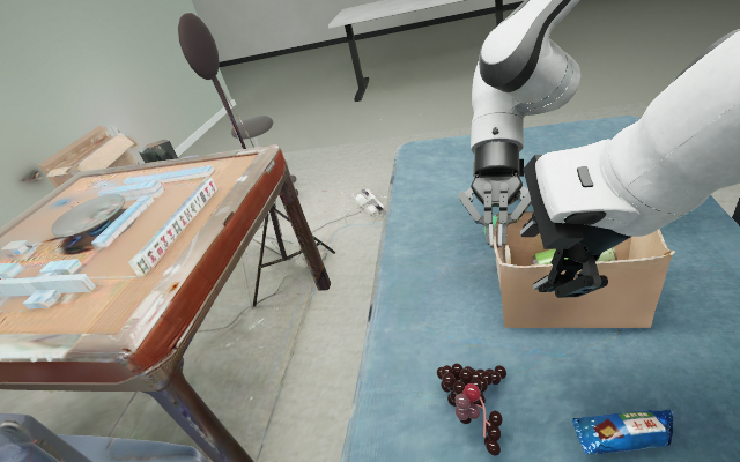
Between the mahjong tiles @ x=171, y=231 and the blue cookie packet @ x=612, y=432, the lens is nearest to the blue cookie packet.
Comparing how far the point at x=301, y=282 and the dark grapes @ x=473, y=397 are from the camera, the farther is the point at x=301, y=282.
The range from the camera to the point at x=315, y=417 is 5.0 ft.
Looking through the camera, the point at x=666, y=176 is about 1.0 ft away.
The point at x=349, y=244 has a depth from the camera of 7.6 ft.
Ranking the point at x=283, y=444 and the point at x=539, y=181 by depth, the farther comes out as the point at x=283, y=444.
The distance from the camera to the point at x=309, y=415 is 5.0 ft.
